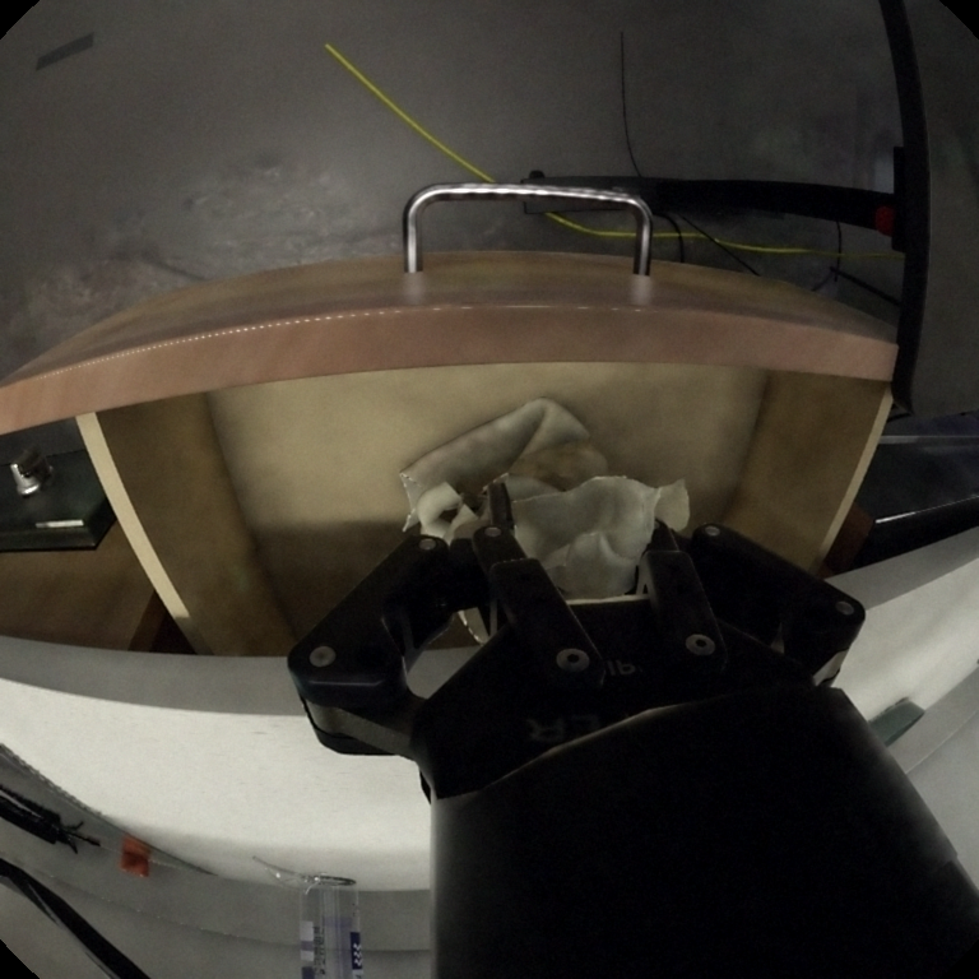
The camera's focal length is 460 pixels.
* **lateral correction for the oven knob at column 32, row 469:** left
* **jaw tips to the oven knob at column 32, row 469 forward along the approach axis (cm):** 9.7
